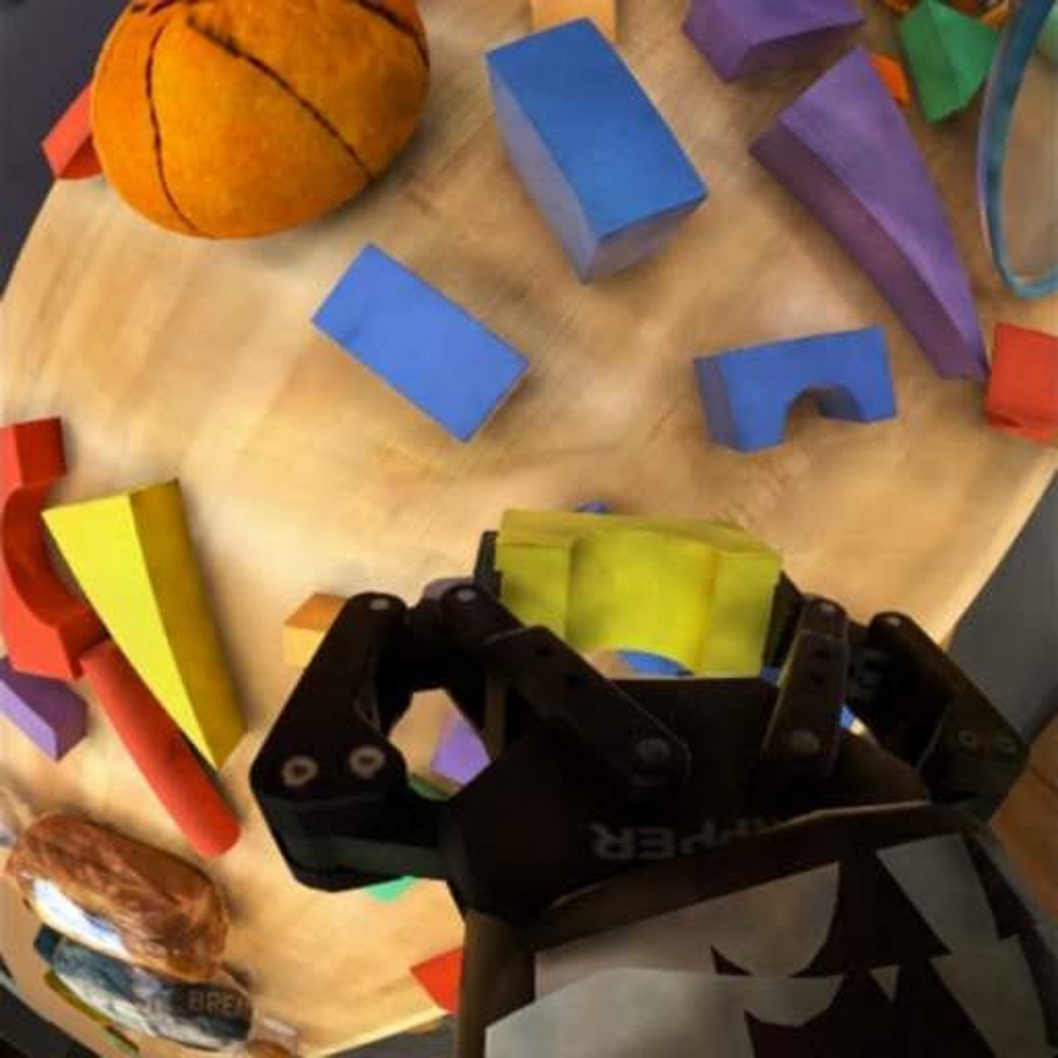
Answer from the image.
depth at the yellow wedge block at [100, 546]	200 millimetres
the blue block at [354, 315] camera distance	175 millimetres
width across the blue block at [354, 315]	36 millimetres
